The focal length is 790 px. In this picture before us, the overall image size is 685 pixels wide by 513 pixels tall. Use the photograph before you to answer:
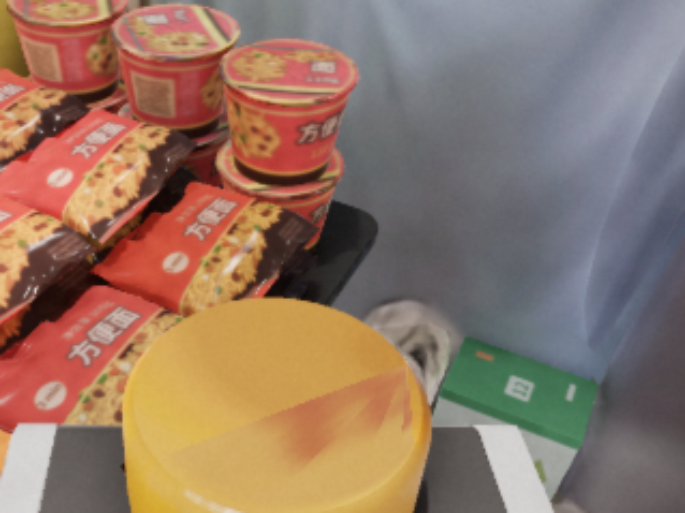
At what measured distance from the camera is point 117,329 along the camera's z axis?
24.73 inches

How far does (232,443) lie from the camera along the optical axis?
7.1 cm

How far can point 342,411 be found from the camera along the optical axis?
0.075 m

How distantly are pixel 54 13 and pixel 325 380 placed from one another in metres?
0.885

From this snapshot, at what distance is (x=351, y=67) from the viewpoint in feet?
2.666

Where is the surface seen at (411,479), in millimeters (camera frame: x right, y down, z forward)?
(6, 20, 72)

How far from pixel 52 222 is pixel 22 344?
11.7cm

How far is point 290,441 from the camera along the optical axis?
0.235 ft

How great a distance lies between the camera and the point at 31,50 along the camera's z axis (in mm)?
870

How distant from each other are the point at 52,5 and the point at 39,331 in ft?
1.394

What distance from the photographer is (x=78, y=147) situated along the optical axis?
30.07 inches

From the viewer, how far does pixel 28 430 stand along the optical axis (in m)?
0.085

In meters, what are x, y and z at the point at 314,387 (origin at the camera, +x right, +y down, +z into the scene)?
(-0.003, 0.013, 0.077)

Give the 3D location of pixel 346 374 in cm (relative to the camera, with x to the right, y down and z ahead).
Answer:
(0.0, 1.2, 7.9)

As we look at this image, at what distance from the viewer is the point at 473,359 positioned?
1.573 metres
